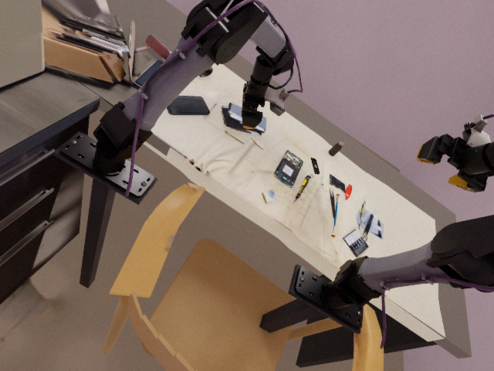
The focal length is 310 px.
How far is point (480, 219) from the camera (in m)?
0.447
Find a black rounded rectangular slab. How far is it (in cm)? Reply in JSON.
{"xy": [194, 108], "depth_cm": 92.3}
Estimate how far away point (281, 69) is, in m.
0.853
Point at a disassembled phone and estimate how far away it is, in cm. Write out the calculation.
Position in the image: (290, 174)
Endpoints: (278, 163), (298, 173)
Apparent span = √((298 - 278)² + (173 - 163)²) = 22 px
Physical span ≈ 7.4 cm
Depth = focal length × physical span / apparent span = 310 × 7.4 / 22 = 104.3 cm
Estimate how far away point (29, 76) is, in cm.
72.5
